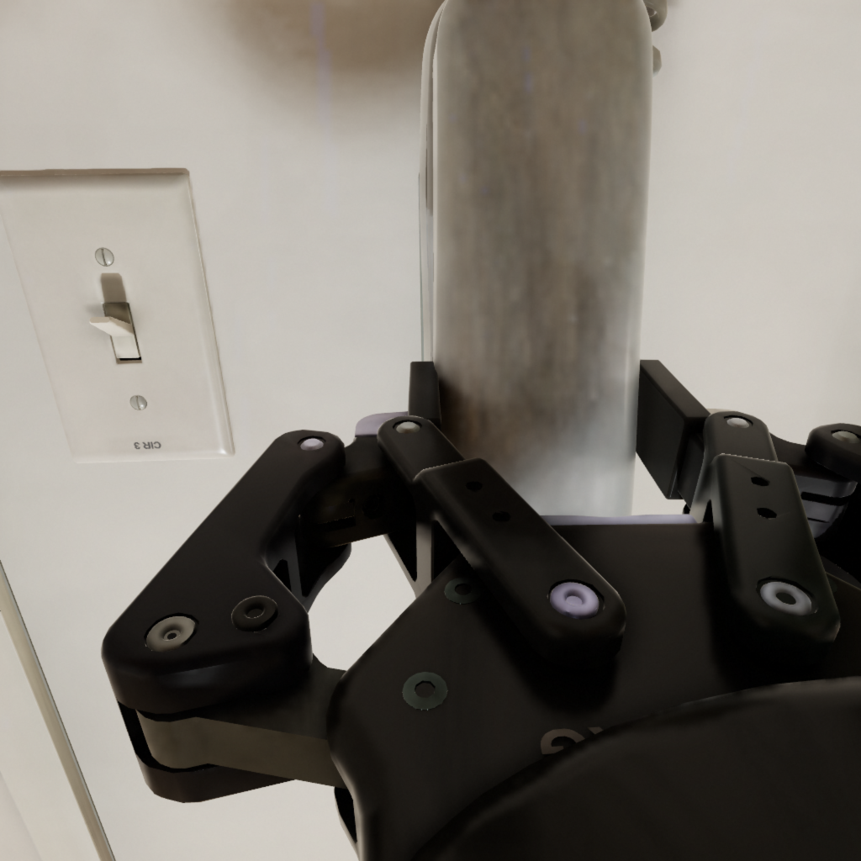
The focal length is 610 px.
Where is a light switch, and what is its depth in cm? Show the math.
Pixel: (94, 235)
Endpoints: (91, 174), (139, 461)
Apparent size = sqrt((139 - 91)**2 + (461 - 174)**2) = 291 px
Real size ~ 11.5 cm
Distance from the camera = focal length * real size / apparent size = 610 * 11.5 / 291 = 24.1 cm
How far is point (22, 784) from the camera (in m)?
0.34
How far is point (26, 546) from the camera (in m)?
0.28
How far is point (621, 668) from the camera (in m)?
0.07
